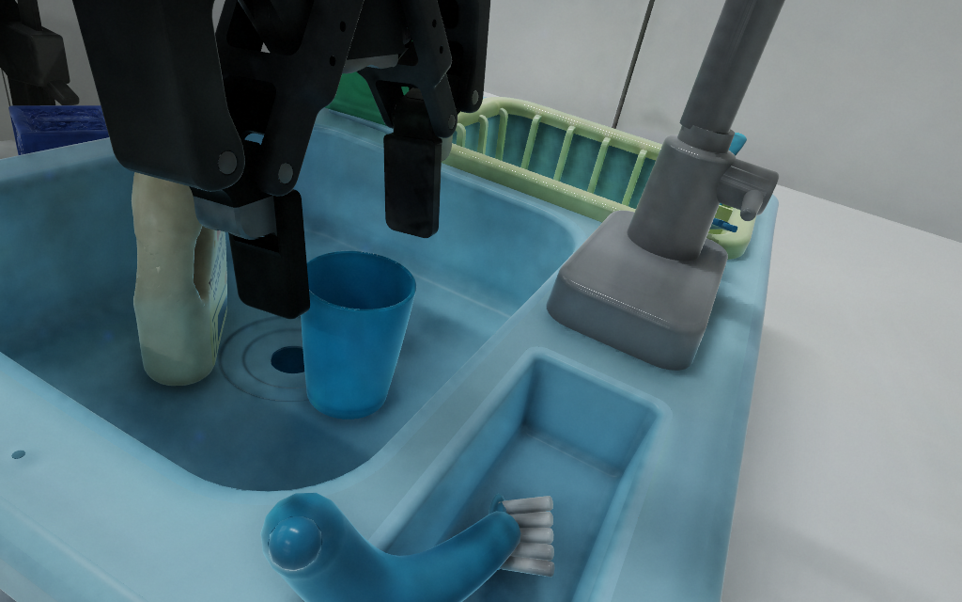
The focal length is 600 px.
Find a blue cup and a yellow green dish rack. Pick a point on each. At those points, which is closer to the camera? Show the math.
Blue cup: pixel (358, 346), depth ~ 20.2 cm
Yellow green dish rack: pixel (557, 196), depth ~ 28.2 cm
Comparison: 20.2 < 28.2
Closer: blue cup
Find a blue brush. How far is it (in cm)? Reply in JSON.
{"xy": [314, 535], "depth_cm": 7.7}
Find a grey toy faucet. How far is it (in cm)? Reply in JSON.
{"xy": [647, 293], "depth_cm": 19.2}
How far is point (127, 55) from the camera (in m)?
0.119
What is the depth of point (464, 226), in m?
0.301
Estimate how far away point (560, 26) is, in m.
0.828
